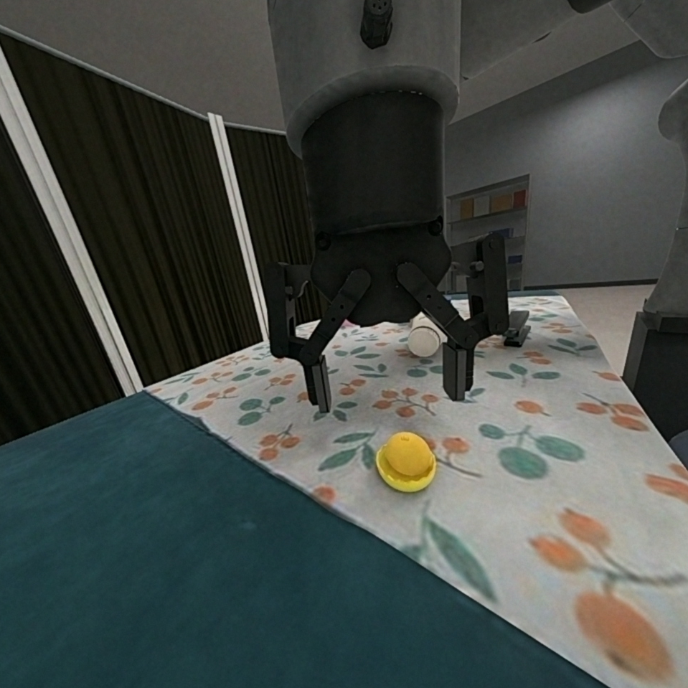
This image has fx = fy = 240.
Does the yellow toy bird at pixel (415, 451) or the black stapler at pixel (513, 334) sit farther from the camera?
the black stapler
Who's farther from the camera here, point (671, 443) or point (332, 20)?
point (671, 443)
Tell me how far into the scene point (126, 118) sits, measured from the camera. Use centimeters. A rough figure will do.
68 centimeters
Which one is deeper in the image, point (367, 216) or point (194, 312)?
point (194, 312)
